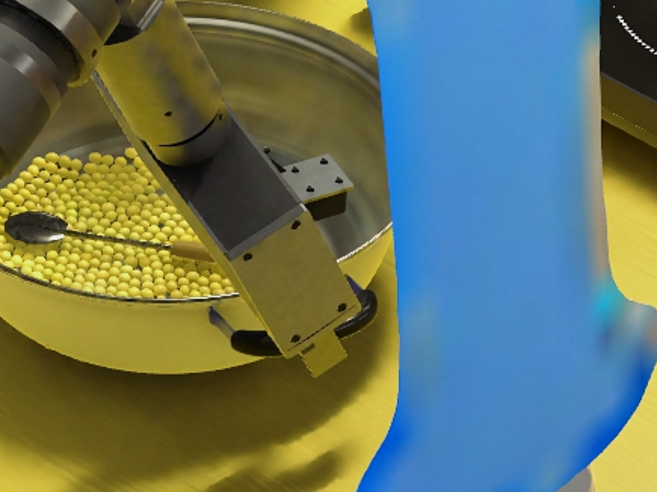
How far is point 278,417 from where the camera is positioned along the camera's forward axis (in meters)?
1.885

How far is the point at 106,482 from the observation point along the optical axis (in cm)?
184.2

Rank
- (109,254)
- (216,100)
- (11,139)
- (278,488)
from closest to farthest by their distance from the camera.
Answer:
(11,139)
(216,100)
(278,488)
(109,254)

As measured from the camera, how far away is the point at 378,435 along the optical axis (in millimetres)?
1874

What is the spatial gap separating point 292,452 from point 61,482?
0.122m

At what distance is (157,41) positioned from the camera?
1611 mm

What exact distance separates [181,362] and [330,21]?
0.376m

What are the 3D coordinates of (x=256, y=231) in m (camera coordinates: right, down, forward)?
(-0.033, -0.007, 1.640)

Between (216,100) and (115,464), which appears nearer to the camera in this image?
(216,100)

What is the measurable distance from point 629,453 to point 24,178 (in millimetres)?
395

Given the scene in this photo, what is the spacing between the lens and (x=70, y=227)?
6.576ft

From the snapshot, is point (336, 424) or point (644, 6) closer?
point (336, 424)

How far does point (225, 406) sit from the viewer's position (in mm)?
1892

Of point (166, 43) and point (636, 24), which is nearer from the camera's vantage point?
point (166, 43)

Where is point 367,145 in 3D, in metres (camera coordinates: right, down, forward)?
(0.022, -0.057, 2.008)

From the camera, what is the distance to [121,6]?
1593mm

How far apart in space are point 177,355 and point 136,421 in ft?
0.142

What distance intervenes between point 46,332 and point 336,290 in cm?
25.3

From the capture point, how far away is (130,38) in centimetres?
160.2

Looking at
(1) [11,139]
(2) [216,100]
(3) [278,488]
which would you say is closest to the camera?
(1) [11,139]

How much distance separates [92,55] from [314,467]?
36.7 centimetres

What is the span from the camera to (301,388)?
6.247 feet

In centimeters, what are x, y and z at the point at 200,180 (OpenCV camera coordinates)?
(-6.0, -3.1, 167.0)
